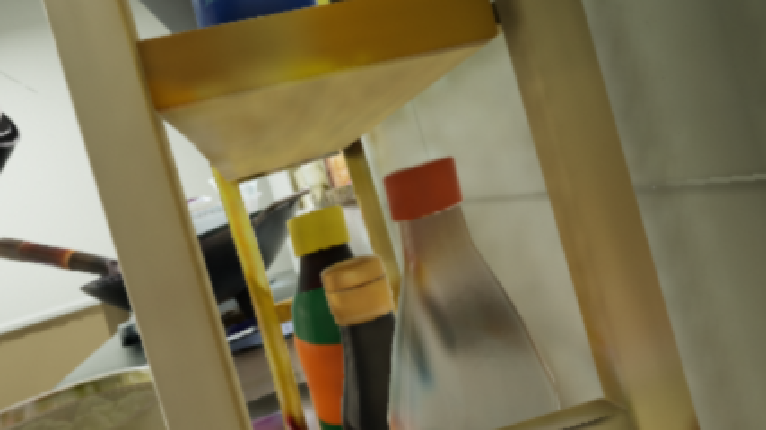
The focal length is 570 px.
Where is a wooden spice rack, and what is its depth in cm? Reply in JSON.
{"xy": [295, 95], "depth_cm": 20.6}
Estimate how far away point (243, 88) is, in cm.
16.3
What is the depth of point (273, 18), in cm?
16.5
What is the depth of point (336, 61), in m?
0.17
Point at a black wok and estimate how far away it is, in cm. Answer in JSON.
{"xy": [94, 264], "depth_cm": 93.8}
